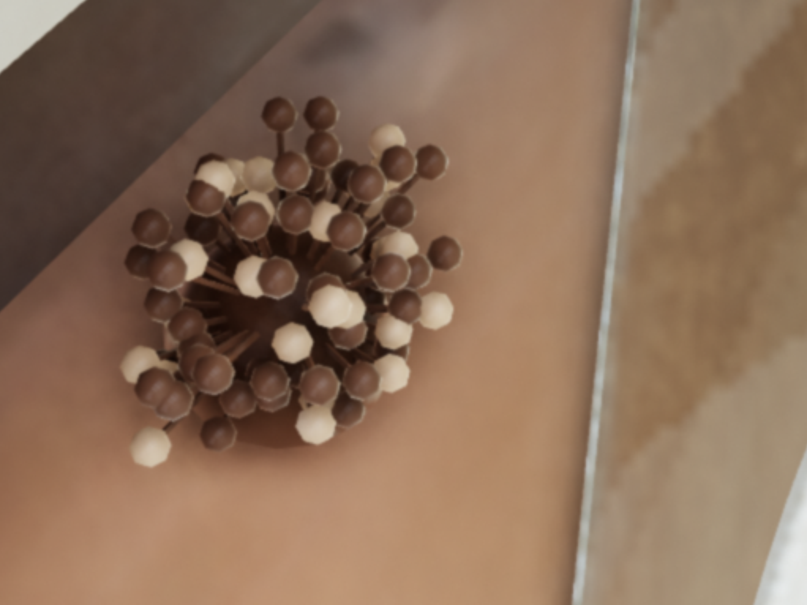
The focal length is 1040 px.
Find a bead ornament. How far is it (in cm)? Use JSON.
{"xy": [304, 375], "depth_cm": 18.4}
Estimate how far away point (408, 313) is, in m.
0.20
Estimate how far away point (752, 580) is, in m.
0.15
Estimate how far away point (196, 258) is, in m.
0.18
